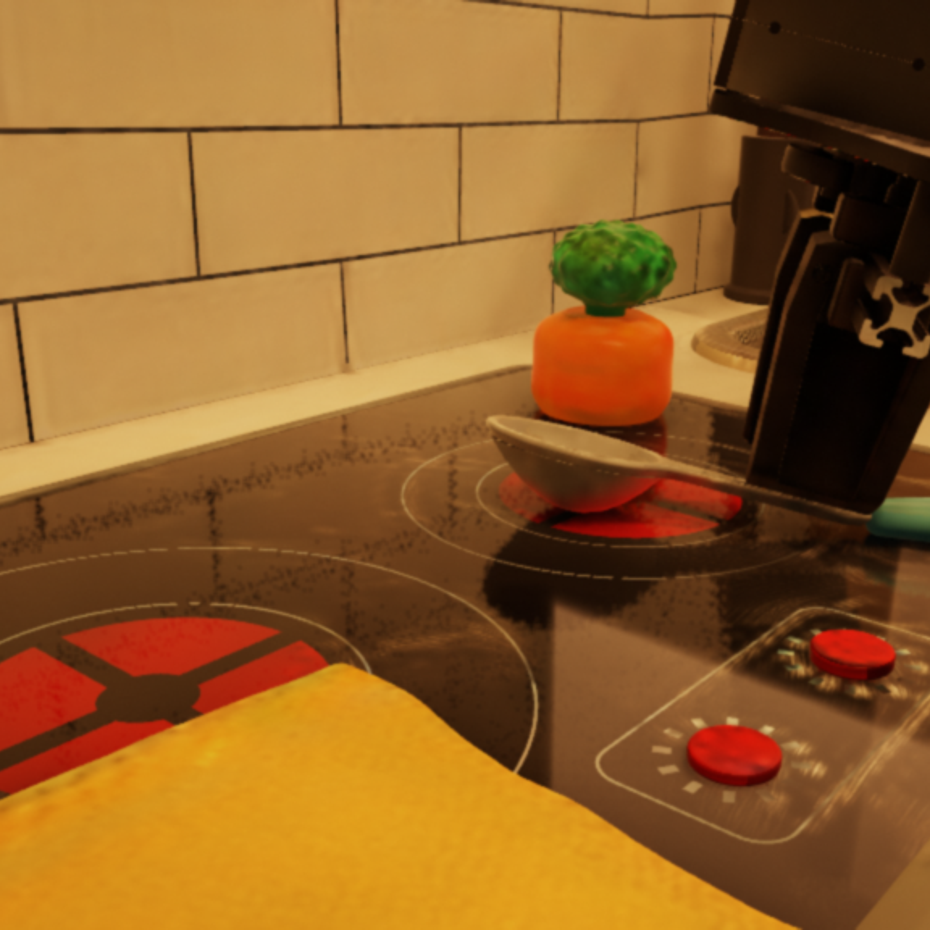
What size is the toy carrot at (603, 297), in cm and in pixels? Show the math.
True size ≈ 5.1 cm
Opposite edges: (600, 425), (606, 219)
Size in the image = √((606 − 600)² + (425 − 219)²) = 206 px
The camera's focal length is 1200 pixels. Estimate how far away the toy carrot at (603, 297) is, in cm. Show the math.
Depth = focal length × true size / size in the image = 1200 × 5.1 / 206 = 29.7 cm
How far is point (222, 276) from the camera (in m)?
0.315
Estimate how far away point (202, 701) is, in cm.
16.4
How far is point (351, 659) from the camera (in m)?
0.178
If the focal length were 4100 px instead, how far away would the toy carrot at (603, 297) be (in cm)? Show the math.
Depth = focal length × true size / size in the image = 4100 × 5.1 / 206 = 101.5 cm
